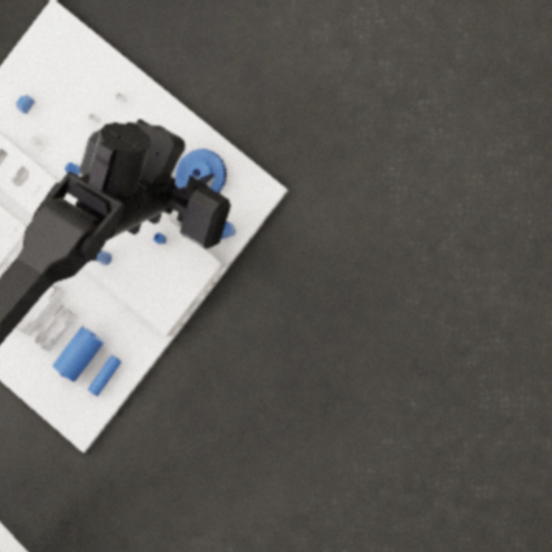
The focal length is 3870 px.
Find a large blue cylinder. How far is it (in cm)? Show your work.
Position in the image: (86, 341)
Edge pixels: (62, 375), (93, 333)
Apparent size = sqrt((93 - 62)**2 + (375 - 333)**2) = 52 px
Actual size ~ 6.1 cm
Distance from the camera = focal length * actual size / apparent size = 3870 * 6.1 / 52 = 454.0 cm
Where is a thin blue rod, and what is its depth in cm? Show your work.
Position in the image: (103, 379)
Edge pixels: (92, 393), (116, 358)
Apparent size = sqrt((116 - 92)**2 + (393 - 358)**2) = 42 px
Actual size ~ 5.0 cm
Distance from the camera = focal length * actual size / apparent size = 3870 * 5.0 / 42 = 460.7 cm
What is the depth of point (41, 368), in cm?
448.2
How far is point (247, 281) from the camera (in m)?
4.421
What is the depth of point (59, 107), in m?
4.527
